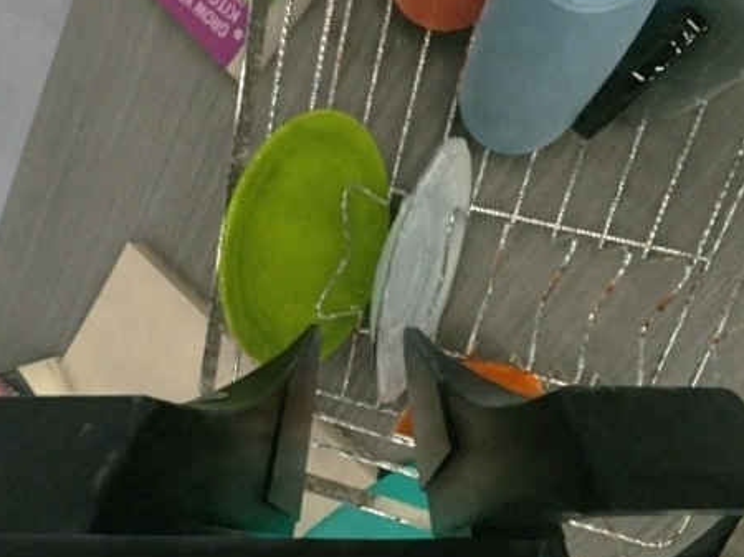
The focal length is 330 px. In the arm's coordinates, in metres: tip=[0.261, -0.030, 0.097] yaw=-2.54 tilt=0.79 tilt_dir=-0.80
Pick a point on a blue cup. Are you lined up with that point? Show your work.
Blue cup: pixel (544, 25)
Spot straight below the gripper: (371, 311)
Gap right in the picture ≈ 0.069 m
Gap up in the picture ≈ 0.115 m
Picture right, in the arm's axes = (cos(yaw), sin(yaw)) = (cos(-2.54), sin(-2.54)) = (-0.824, -0.566)
Picture up, in the arm's axes = (-sin(yaw), cos(yaw)) = (0.566, -0.824)
Move = gap right × picture right + gap up × picture up = 0.069 × (-0.824, -0.566) + 0.115 × (0.566, -0.824) = (0.008, -0.134) m
New position = tip + move = (0.261, -0.030) + (0.008, -0.134) = (0.269, -0.164) m
Length of the move = √(0.008² + (-0.134)²) = 0.134 m
Lined up (within 0.02 m)? 0.134 ≥ 0.02, so no
